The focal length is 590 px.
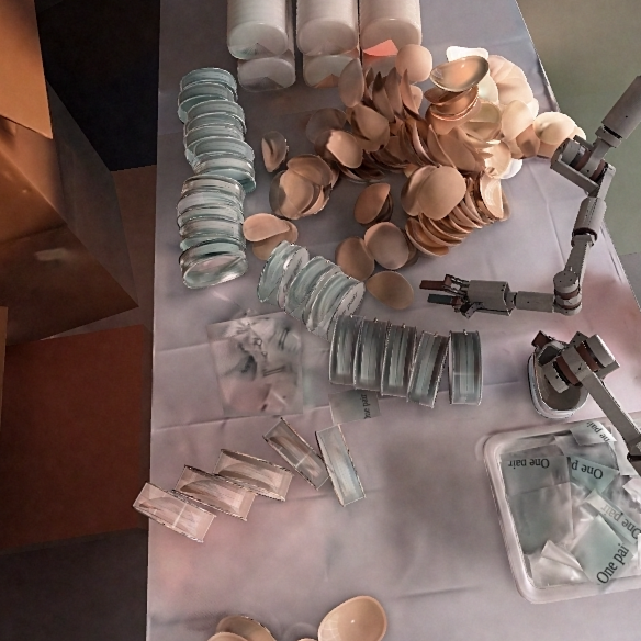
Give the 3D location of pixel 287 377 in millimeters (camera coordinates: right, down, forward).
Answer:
(-76, 129, 1355)

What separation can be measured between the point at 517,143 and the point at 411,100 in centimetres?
32.0

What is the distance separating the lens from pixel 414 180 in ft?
4.678

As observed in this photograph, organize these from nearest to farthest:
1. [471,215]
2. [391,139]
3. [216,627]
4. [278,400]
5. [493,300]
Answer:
[216,627] → [493,300] → [278,400] → [471,215] → [391,139]

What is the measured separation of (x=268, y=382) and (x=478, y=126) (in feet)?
2.757

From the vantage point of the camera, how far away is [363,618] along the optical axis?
113.2 cm

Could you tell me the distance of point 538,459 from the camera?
3.623ft

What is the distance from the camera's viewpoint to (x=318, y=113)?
152.7 centimetres

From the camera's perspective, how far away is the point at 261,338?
1393mm

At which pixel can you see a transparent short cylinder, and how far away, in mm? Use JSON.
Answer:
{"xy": [240, 498], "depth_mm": 1183}

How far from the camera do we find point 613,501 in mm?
1041

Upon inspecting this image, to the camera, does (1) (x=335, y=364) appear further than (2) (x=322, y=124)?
No

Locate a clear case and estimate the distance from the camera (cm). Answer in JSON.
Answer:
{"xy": [468, 359], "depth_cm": 121.6}

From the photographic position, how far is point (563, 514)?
3.415 feet

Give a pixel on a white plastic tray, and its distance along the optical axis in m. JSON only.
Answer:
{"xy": [525, 439], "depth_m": 1.133}

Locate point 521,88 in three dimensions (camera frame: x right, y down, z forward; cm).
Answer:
(55.1, -63.6, 156.5)

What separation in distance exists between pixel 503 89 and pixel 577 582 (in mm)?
1225

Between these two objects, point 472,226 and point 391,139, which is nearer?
point 472,226

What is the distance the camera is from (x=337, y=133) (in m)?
1.492

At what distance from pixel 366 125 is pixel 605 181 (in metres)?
0.584
